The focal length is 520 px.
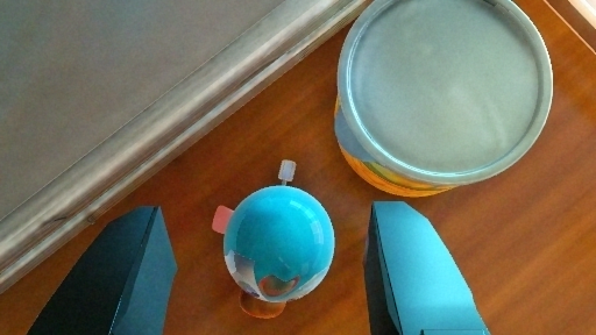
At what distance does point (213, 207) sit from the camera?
211 mm

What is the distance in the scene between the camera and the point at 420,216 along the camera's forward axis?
12.1cm

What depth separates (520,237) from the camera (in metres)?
0.207

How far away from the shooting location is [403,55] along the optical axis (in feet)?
0.540

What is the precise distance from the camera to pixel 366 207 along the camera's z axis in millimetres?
210

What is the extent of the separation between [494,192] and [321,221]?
97mm

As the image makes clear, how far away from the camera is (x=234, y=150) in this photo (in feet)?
0.703

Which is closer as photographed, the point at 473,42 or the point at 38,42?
the point at 38,42

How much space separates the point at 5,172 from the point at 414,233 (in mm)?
113

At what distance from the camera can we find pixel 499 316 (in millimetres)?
203

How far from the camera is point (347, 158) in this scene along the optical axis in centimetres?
20.8

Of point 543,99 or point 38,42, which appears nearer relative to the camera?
point 38,42

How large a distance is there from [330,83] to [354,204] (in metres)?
0.052

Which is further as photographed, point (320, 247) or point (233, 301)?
point (233, 301)

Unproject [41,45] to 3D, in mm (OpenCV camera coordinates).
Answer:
(-56, -27, 114)

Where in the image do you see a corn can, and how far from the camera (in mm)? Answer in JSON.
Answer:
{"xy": [459, 97], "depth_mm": 163}

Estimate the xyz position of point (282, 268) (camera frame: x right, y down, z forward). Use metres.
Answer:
(-0.004, 0.027, 0.138)

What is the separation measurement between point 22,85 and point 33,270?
4.58 inches
